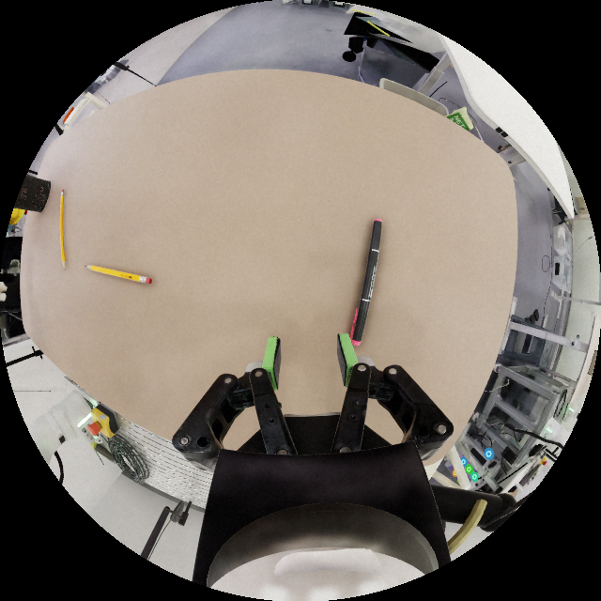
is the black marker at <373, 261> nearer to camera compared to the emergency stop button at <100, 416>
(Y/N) Y
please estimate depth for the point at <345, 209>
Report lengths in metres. 0.199 m.
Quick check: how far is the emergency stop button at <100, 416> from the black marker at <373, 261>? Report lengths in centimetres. Around 76.0 cm, point to point.
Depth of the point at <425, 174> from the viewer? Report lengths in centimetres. Looks like 19.2 cm.
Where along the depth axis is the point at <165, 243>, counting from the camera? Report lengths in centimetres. The depth is 20.0 cm.
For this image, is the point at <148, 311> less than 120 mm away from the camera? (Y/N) N
